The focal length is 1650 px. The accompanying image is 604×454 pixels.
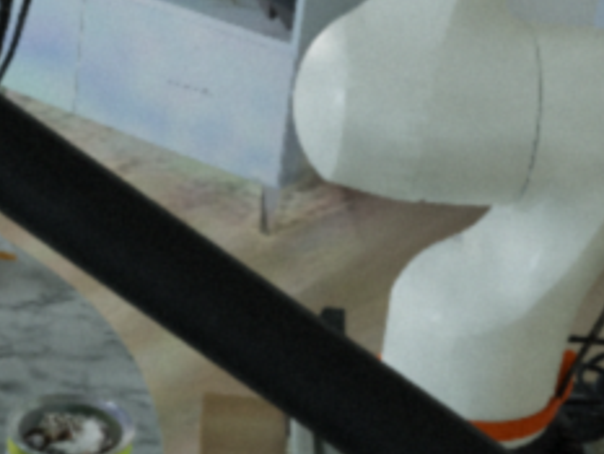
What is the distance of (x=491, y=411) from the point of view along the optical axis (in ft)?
3.21

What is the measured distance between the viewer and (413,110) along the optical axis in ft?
2.94

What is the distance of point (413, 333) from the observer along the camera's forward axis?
978mm

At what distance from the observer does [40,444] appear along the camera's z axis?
44.82 inches

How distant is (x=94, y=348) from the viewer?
1352 millimetres

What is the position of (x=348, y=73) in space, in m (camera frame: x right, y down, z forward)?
(0.026, -0.083, 0.898)

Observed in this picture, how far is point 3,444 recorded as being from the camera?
1.21 meters

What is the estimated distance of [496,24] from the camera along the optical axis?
3.011 ft

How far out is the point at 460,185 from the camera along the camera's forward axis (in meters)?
0.92

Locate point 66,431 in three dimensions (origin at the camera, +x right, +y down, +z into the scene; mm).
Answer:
(-161, 140, 1150)

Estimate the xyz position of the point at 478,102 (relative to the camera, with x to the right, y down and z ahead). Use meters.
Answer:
(0.097, -0.068, 0.899)

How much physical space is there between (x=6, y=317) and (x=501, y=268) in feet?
1.81

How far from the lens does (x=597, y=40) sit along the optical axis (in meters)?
0.93
